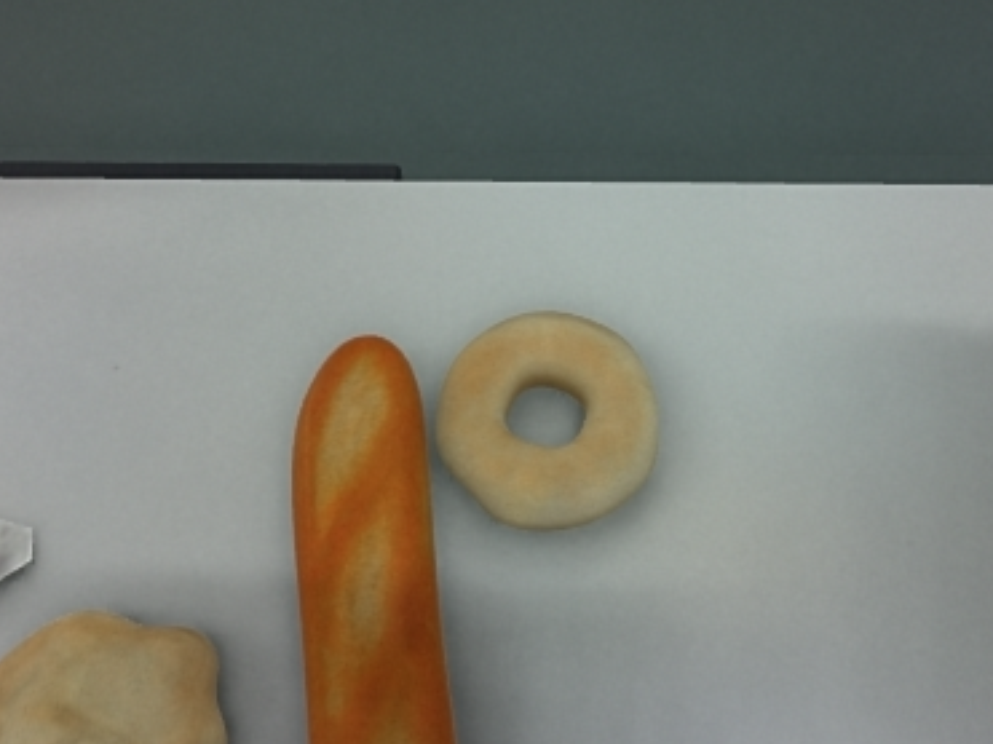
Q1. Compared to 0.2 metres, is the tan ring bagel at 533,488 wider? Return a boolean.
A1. False

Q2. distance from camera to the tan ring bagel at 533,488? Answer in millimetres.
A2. 382 millimetres from the camera.

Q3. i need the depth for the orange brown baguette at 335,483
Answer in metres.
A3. It's about 0.372 metres away.

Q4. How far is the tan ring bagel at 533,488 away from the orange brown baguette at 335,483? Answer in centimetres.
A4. That's roughly 8.5 centimetres.

